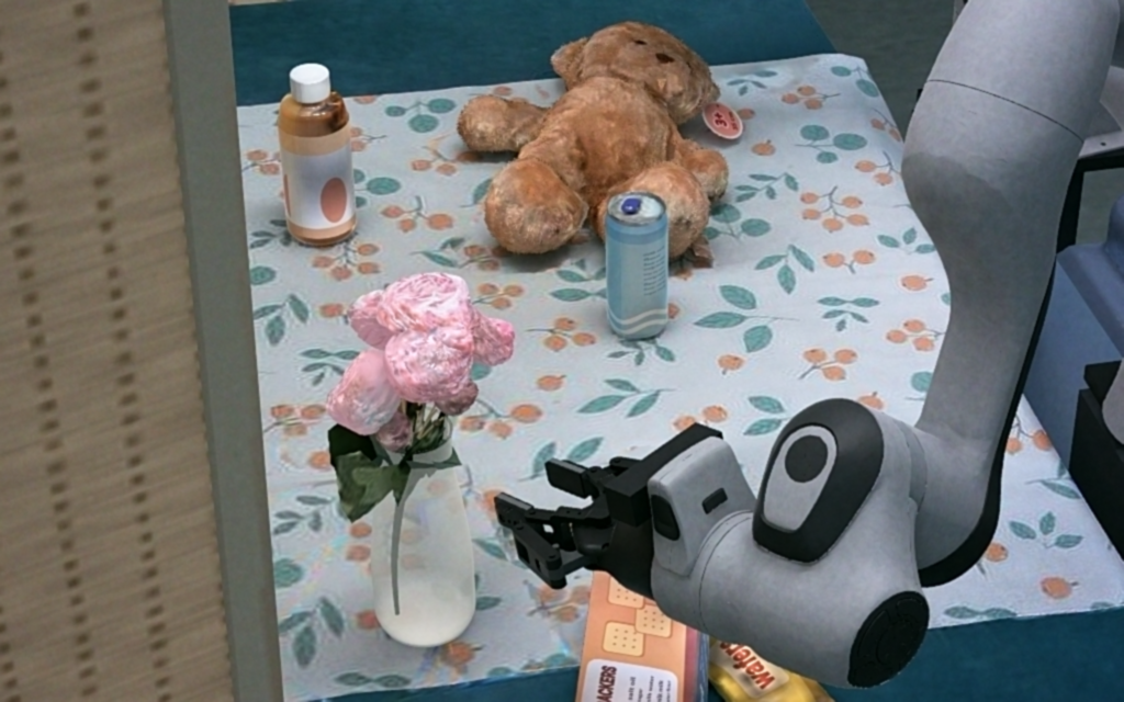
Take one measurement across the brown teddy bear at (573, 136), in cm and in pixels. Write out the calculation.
Actual span ≈ 24.4 cm
Edge pixels: (457, 132), (696, 142)
Span in the image = √((696 - 457)² + (142 - 132)²) = 239 px
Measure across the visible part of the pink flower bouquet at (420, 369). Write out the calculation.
Actual span ≈ 17.3 cm
Edge pixels: (393, 495), (442, 273)
Span in the image = √((442 - 393)² + (495 - 273)²) = 227 px
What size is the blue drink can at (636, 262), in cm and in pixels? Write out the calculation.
Actual span ≈ 13.6 cm
Edge pixels: (636, 190), (636, 337)
Span in the image = 337 - 190 = 147 px
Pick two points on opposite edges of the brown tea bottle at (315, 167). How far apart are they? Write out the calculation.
Actual span ≈ 6.7 cm
Edge pixels: (282, 170), (352, 165)
Span in the image = √((352 - 282)² + (170 - 165)²) = 70 px
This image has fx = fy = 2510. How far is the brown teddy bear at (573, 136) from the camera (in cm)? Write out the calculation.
Depth = focal length · actual span / span in the image = 2510 · 24.4 / 239 = 256.3 cm
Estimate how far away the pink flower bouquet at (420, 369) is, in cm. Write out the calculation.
Depth = focal length · actual span / span in the image = 2510 · 17.3 / 227 = 191.3 cm
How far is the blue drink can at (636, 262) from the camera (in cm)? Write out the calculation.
Depth = focal length · actual span / span in the image = 2510 · 13.6 / 147 = 232.2 cm
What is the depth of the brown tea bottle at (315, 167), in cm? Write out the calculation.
Depth = focal length · actual span / span in the image = 2510 · 6.7 / 70 = 240.2 cm
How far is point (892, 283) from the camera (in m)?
2.382
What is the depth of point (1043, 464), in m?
2.159
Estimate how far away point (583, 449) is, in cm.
218.6
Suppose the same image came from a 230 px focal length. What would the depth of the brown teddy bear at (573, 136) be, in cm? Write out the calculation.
Depth = focal length · actual span / span in the image = 230 · 24.4 / 239 = 23.5 cm
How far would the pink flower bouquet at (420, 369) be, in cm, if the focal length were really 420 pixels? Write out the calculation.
Depth = focal length · actual span / span in the image = 420 · 17.3 / 227 = 32.0 cm
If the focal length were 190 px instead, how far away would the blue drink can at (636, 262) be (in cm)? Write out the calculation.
Depth = focal length · actual span / span in the image = 190 · 13.6 / 147 = 17.6 cm
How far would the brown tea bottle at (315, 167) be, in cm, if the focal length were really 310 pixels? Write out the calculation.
Depth = focal length · actual span / span in the image = 310 · 6.7 / 70 = 29.7 cm
